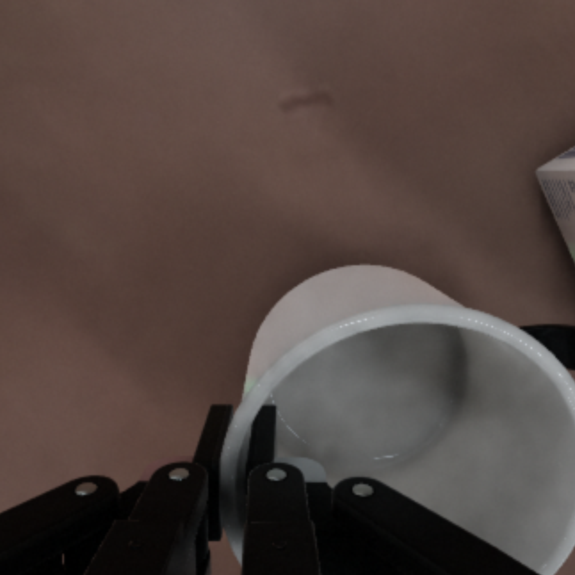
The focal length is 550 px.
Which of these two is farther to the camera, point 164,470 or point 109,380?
point 109,380

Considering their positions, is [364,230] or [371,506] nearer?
[371,506]

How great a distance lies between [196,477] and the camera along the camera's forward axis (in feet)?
0.382

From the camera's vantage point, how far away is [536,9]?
0.704ft

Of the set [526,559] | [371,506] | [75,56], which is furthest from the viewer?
[75,56]

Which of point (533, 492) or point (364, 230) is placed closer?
point (533, 492)

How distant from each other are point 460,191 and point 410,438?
103 mm

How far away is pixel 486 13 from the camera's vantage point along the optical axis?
0.704 ft

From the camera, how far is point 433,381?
215mm

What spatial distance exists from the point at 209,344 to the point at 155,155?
80 mm

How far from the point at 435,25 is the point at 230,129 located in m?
0.087

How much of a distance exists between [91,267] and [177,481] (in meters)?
0.137

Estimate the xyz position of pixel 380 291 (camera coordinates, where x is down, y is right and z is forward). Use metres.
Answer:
(0.001, 0.026, 0.153)

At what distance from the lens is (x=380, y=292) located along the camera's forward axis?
0.495ft

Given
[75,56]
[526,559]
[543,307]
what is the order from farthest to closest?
[543,307] → [75,56] → [526,559]

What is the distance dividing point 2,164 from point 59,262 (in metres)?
0.043

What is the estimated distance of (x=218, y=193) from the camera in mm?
225

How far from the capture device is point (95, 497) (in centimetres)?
10.9

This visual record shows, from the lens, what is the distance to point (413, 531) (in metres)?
0.099

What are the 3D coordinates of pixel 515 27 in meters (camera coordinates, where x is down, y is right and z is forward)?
(-0.099, 0.087, 0.216)

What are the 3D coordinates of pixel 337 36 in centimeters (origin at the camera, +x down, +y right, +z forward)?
(-9.5, 1.9, 21.5)

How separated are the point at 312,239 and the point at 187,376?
8.1 cm

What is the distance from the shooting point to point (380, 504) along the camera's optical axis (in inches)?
4.21
